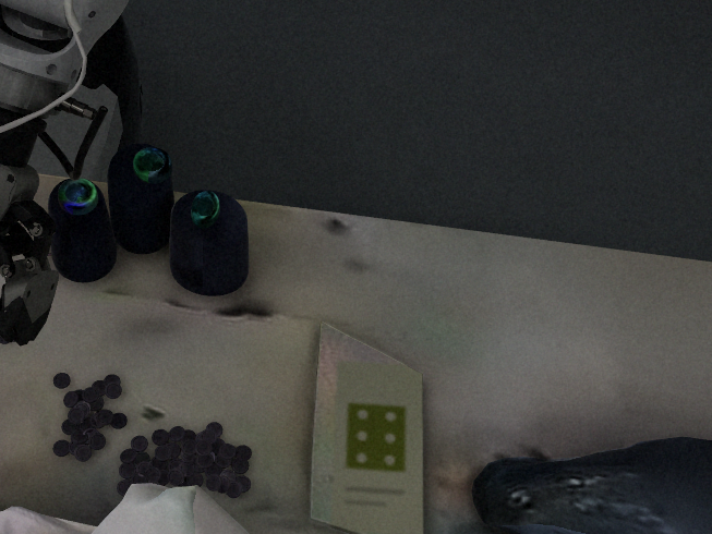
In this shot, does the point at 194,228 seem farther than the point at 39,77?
Yes

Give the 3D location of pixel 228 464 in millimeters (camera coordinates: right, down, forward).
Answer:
(-107, 166, 1101)

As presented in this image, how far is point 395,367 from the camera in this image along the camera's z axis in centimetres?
115.4

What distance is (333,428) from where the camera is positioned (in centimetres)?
111.9

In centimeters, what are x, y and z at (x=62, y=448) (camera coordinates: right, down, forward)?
(-24.5, 15.1, 109.4)

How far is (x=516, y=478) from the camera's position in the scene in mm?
1091

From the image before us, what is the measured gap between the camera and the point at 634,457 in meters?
1.103

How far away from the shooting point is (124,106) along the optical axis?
5.745 feet

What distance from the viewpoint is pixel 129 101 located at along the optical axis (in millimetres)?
1767

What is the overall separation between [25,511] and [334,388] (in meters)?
0.282

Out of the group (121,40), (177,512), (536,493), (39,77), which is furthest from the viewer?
(121,40)

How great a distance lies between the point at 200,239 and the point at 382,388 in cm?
20.5

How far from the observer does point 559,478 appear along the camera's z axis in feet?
3.542

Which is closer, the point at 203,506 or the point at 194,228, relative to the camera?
the point at 203,506

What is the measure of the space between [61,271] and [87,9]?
40.0 centimetres

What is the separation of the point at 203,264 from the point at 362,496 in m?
0.240

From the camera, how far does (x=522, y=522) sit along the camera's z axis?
1074 millimetres

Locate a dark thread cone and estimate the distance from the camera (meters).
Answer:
(209,271), 1.141 meters
